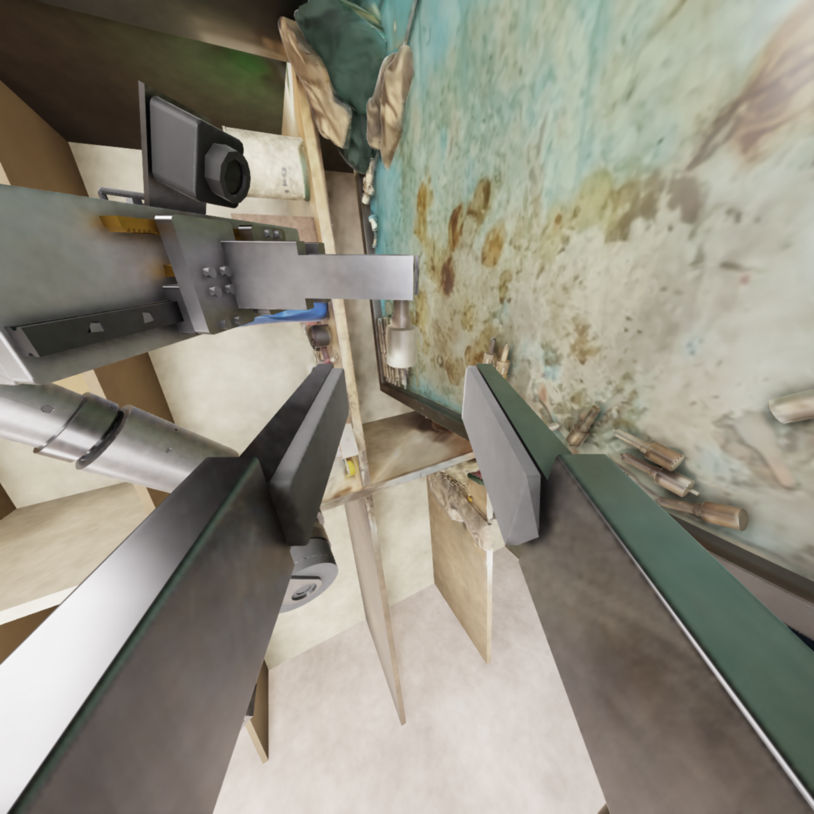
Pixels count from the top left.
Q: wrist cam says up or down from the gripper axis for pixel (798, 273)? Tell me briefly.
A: Needs to go up.
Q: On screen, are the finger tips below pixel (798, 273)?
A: Yes.
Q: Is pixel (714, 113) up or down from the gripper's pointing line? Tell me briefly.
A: Shift up.
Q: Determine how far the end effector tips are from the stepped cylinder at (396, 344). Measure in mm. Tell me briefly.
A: It's 48mm.
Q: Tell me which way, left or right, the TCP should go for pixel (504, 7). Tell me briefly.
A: Easy: right.
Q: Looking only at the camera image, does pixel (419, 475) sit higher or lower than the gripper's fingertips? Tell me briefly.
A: Pixel (419, 475) is lower in the camera image.
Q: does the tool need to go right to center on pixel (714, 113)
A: yes
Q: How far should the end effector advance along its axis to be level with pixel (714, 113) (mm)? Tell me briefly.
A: Around 142mm forward.
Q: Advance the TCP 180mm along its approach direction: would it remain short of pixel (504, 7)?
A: yes
